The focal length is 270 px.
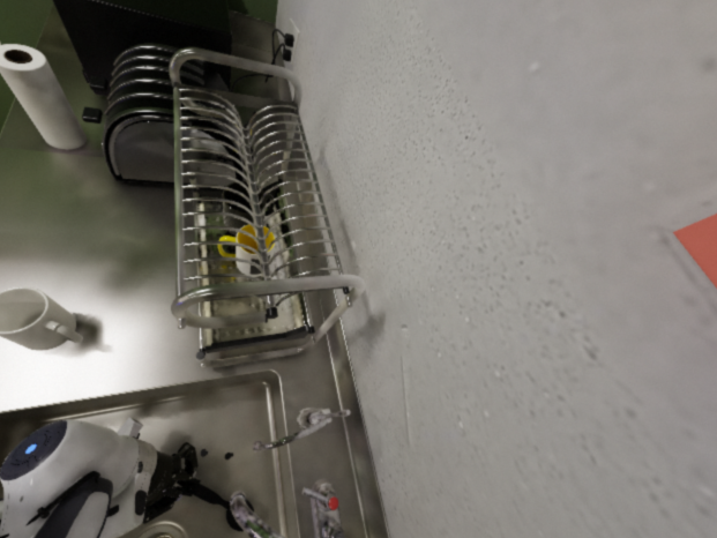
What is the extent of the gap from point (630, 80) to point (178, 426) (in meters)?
0.89

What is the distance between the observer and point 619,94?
20.7cm

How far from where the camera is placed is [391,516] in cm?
44.6

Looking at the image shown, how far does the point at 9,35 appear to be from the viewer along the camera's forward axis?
92.2 cm

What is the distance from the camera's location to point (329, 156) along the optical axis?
66.2cm

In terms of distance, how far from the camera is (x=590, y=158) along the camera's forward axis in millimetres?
219

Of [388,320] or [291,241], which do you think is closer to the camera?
[388,320]

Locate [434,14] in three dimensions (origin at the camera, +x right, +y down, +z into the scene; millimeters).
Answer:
(84, -299, 355)

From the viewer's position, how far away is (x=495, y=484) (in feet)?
0.92

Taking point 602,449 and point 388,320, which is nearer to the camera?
point 602,449

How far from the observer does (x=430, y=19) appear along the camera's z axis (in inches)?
14.23

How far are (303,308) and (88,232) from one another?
0.53 m

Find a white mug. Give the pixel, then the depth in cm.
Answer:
(19, 316), 42.5 cm

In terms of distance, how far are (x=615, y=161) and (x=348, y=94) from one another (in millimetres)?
494

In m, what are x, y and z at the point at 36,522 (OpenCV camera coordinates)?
(-0.370, 0.290, 0.251)

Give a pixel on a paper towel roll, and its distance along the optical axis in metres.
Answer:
(38, 97), 0.540 metres

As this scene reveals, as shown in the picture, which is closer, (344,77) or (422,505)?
(422,505)

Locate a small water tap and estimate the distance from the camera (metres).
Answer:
[305, 417], 0.520 metres

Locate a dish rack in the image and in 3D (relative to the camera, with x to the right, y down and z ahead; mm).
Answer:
[241, 318], at (-170, 72, 362)

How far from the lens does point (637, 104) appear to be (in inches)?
7.83

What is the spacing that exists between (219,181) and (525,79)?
28.98 inches
